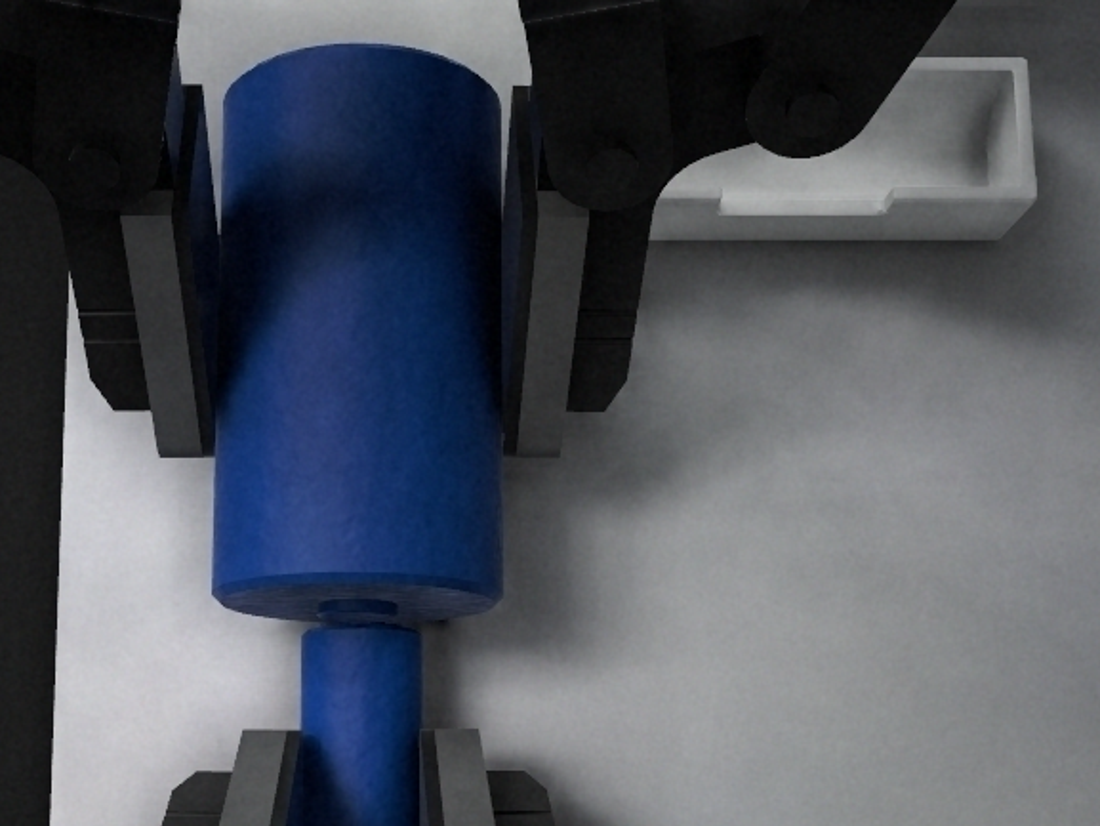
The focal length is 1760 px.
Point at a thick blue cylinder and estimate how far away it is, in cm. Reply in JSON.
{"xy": [346, 262], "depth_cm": 18.8}
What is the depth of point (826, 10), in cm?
15.5
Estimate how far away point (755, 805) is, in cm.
21.1
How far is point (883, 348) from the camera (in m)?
0.22
